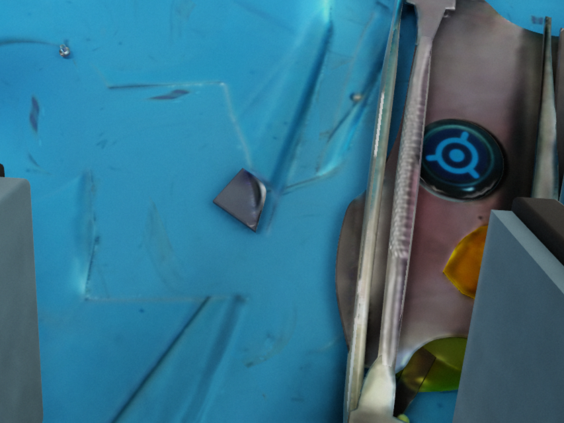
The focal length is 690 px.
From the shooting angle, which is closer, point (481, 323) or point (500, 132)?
point (481, 323)

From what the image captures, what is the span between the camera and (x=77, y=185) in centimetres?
13.9

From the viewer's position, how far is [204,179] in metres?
0.142

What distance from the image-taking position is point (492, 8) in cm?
16.1

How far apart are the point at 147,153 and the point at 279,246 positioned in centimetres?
3.5

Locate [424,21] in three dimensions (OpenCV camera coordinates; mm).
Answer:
(32, -43, 155)

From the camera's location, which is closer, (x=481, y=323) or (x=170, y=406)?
(x=481, y=323)

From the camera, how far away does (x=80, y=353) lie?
12.5 centimetres

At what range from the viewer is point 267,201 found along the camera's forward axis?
0.140 meters

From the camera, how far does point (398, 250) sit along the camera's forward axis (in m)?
0.128

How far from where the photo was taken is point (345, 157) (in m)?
0.145

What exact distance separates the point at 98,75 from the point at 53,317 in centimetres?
5.6

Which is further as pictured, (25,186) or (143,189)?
(143,189)

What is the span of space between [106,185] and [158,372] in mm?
40

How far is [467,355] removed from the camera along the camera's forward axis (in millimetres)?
71

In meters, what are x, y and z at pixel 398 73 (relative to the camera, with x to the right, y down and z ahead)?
(0.026, -0.031, 0.155)
